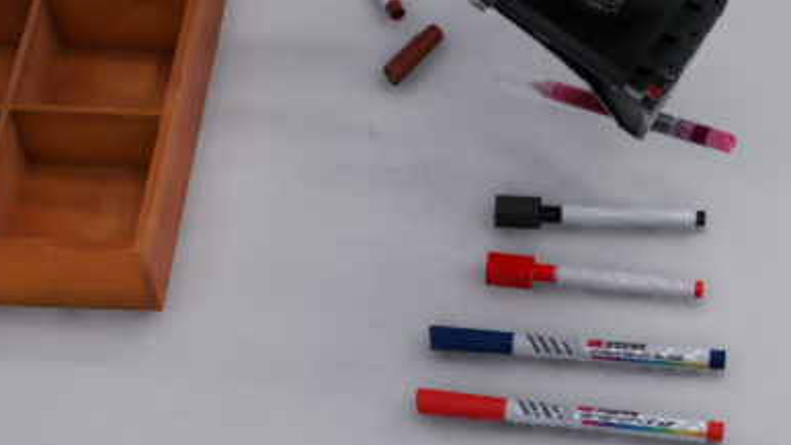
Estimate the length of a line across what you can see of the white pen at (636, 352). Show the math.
Physical size ≈ 10.0 cm
Edges: (512, 342), (724, 360)
Size in the image = √((724 - 512)² + (360 - 342)²) = 213 px
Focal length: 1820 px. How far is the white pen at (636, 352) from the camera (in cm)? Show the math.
Distance from the camera = focal length × physical size / size in the image = 1820 × 10.0 / 213 = 85.4 cm
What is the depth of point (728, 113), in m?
0.96
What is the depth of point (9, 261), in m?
0.88
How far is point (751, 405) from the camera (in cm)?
84.9
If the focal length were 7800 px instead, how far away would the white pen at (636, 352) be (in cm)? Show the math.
Distance from the camera = focal length × physical size / size in the image = 7800 × 10.0 / 213 = 366.2 cm
